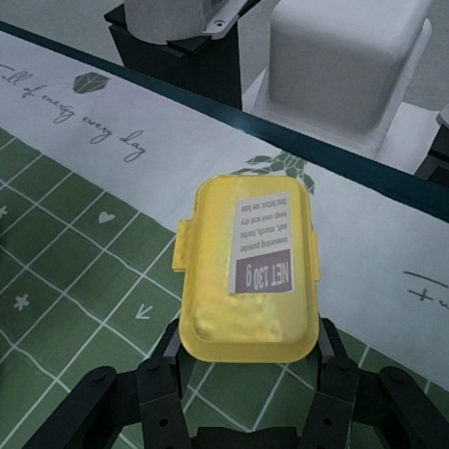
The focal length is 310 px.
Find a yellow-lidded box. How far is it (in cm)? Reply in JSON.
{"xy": [255, 319], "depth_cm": 12.3}
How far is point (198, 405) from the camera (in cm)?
22.9
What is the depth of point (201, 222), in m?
0.14
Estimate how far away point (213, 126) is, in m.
0.37
